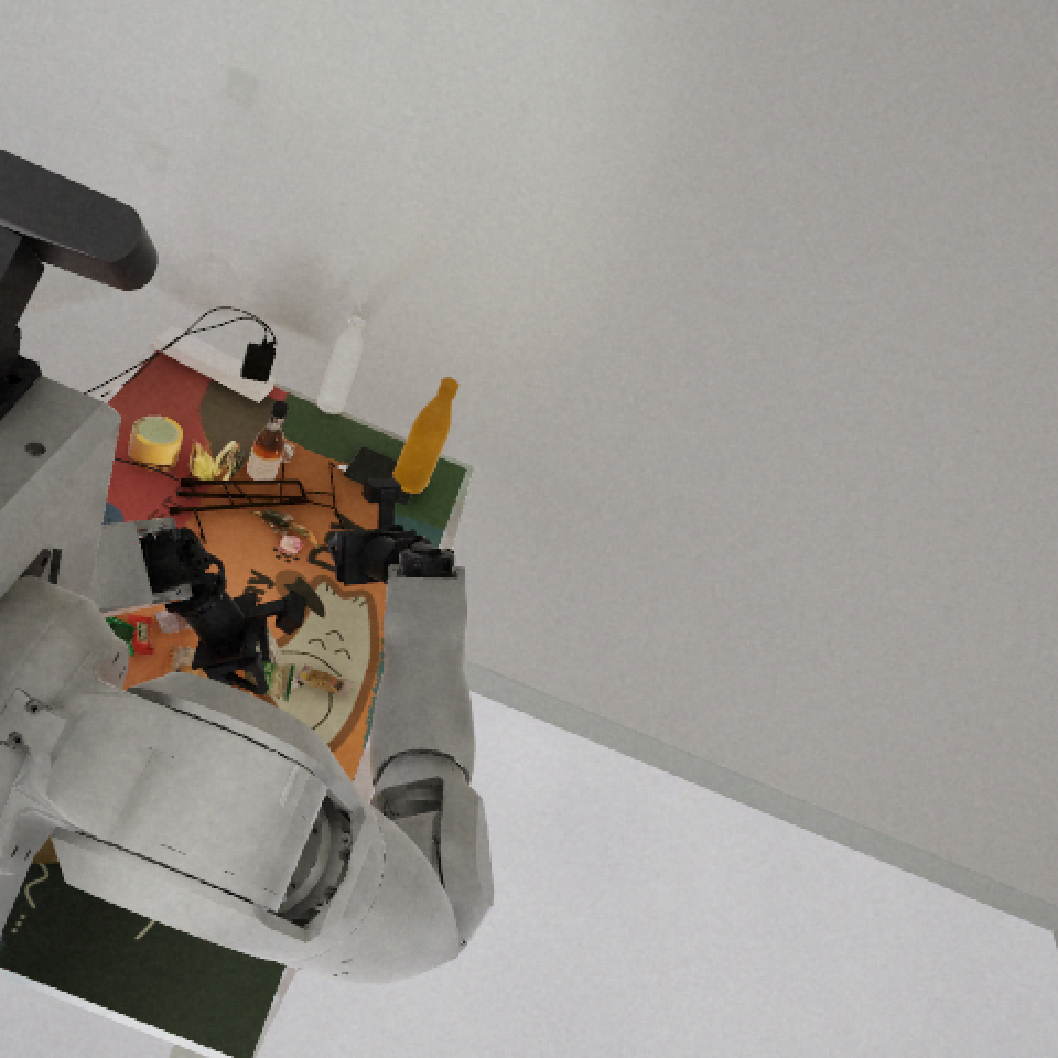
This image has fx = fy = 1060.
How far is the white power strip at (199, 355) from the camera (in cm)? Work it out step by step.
True size: about 21.6 cm
Edge pixels: (160, 335), (268, 392)
Size in the image = sqrt((268 - 160)^2 + (392 - 335)^2) = 122 px
Distance = focal length * true size / size in the image = 1060 * 21.6 / 122 = 187.7 cm
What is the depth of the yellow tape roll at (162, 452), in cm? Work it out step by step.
True size: about 9.0 cm
Edge pixels: (150, 471), (159, 416)
Size in the image = sqrt((159 - 150)^2 + (471 - 416)^2) = 56 px
Distance = focal length * true size / size in the image = 1060 * 9.0 / 56 = 170.4 cm
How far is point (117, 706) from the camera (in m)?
0.510
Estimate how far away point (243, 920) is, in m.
0.512
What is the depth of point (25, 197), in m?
0.505
